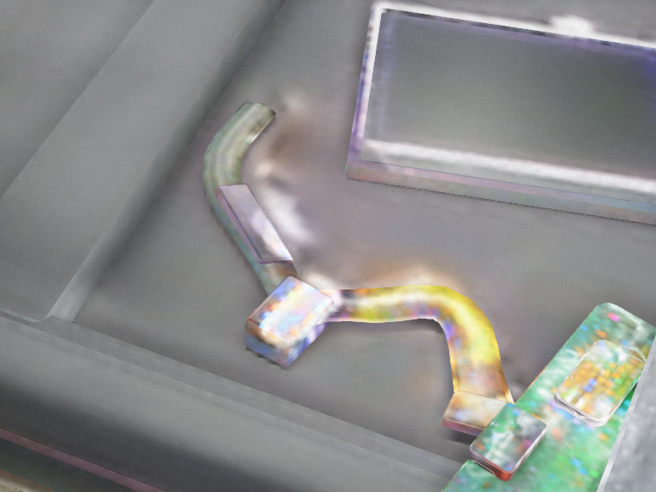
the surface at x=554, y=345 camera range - 0.247 meters.
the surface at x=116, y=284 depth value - 0.247 meters.
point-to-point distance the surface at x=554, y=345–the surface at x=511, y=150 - 0.045 meters.
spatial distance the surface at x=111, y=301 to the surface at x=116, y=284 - 0.004 meters.
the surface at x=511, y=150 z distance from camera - 0.275 meters.
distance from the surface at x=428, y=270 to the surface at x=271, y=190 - 0.033 meters.
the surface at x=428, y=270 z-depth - 0.257 meters.
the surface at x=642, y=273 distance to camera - 0.261 meters.
